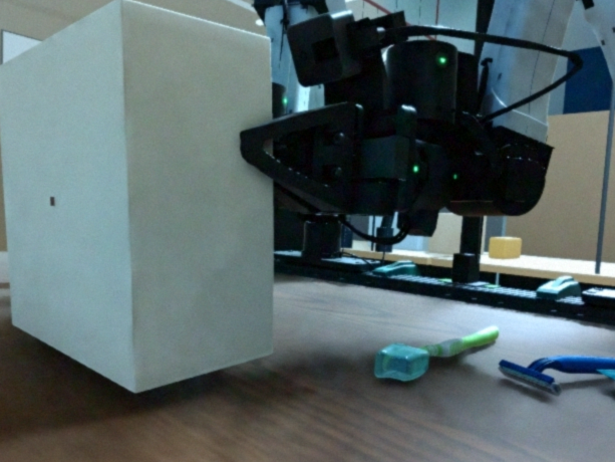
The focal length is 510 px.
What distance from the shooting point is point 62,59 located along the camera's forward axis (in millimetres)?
282

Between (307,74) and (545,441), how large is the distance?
0.260m

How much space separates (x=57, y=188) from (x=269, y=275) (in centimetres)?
13.5

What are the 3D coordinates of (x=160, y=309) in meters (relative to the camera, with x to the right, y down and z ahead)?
(-0.075, 0.040, 0.256)

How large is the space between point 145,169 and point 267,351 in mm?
133

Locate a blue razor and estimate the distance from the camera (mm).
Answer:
(537,371), 327 mm

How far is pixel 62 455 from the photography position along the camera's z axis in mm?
205

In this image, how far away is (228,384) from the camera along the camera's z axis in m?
0.304

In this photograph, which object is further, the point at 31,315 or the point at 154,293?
the point at 31,315

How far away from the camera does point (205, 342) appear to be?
0.277m

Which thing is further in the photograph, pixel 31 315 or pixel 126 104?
pixel 31 315

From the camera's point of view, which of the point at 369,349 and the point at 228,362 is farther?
the point at 369,349

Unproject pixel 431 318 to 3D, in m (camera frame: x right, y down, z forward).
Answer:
(0.133, 0.094, 0.547)

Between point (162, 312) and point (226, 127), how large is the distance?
0.105 m

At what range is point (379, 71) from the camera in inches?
13.54

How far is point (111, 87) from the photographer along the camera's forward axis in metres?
0.245

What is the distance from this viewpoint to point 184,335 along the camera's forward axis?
10.51 inches

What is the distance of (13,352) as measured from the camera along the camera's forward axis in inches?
13.49
